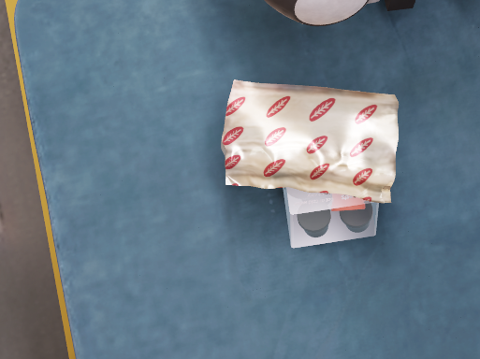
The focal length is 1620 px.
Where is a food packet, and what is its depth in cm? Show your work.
Location: (351, 134)
Endpoints: (223, 130), (395, 149)
Span in pixels = √((395 - 223)² + (149 - 130)²) = 173 px
Real span ≈ 14.8 cm
Depth = focal length × real span / span in pixels = 1620 × 14.8 / 173 = 138.6 cm
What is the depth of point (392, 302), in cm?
142.9
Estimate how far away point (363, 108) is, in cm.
139.5
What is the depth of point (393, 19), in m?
1.553
